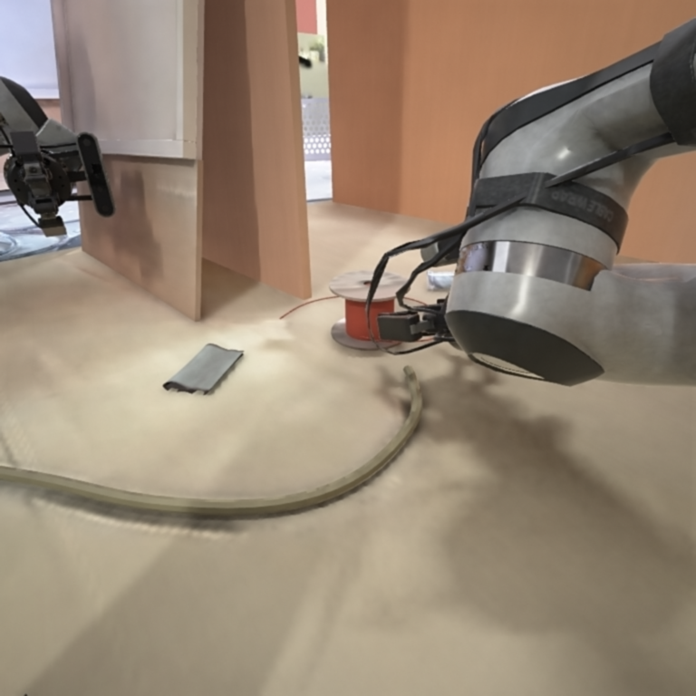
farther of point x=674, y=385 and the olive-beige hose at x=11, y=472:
The olive-beige hose at x=11, y=472.
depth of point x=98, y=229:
96.3 cm.
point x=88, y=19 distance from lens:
81.3 cm.
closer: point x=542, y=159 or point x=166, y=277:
Point x=542, y=159.
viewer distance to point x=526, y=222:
25.5 cm.
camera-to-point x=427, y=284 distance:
81.3 cm.
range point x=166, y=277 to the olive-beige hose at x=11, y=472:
42.2 cm.
